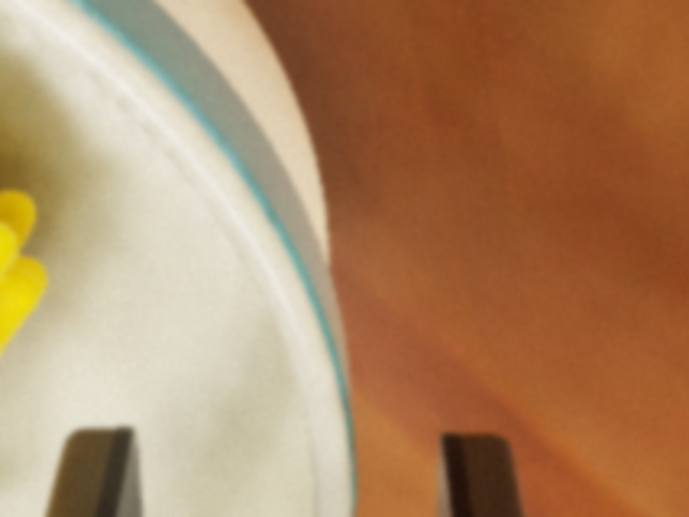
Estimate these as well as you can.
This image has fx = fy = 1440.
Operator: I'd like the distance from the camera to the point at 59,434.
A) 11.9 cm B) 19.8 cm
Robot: B
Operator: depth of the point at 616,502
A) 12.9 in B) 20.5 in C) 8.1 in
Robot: C
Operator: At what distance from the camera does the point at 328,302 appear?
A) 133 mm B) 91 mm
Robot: A
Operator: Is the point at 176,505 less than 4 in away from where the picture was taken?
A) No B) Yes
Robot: A
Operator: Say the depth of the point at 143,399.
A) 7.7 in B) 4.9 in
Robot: A
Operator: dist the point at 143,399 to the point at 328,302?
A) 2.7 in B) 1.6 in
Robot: A
